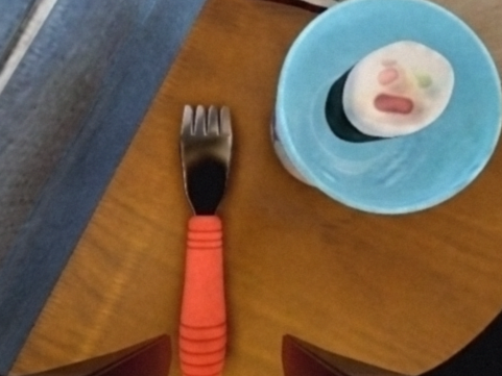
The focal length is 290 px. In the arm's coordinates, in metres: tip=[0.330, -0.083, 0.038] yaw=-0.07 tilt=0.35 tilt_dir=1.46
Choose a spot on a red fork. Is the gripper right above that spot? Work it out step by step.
Red fork: pixel (205, 347)
Where the gripper would land: (227, 297)
Error right in the picture: about -0.011 m
Error up in the picture: about -0.016 m
Picture right, in the arm's axes = (cos(yaw), sin(yaw)) = (cos(-0.07), sin(-0.07)) = (0.998, -0.070)
Picture up, in the arm's axes = (-sin(yaw), cos(yaw)) = (0.070, 0.998)
Move = error right * picture right + error up * picture up = -0.011 * (0.998, -0.070) + (-0.016) * (0.070, 0.998) = (-0.012, -0.015) m
Goal = tip + move = (0.330, -0.083) + (-0.012, -0.015) = (0.318, -0.098) m
Length of the move = sqrt((-0.012)^2 + (-0.015)^2) = 0.019 m
Lined up (within 0.02 m)? 0.019 < 0.02, so yes
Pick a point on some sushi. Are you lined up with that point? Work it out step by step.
Sushi: pixel (378, 108)
Where the gripper would land: (227, 297)
Error right in the picture: about 0.047 m
Error up in the picture: about 0.086 m
Picture right, in the arm's axes = (cos(yaw), sin(yaw)) = (cos(-0.07), sin(-0.07)) = (0.998, -0.070)
Picture up, in the arm's axes = (-sin(yaw), cos(yaw)) = (0.070, 0.998)
Move = error right * picture right + error up * picture up = 0.047 * (0.998, -0.070) + 0.086 * (0.070, 0.998) = (0.053, 0.083) m
Goal = tip + move = (0.330, -0.083) + (0.053, 0.083) = (0.383, 0.000) m
Length of the move = sqrt(0.053^2 + 0.083^2) = 0.098 m
Lined up (within 0.02 m)? 0.098 >= 0.02, so no
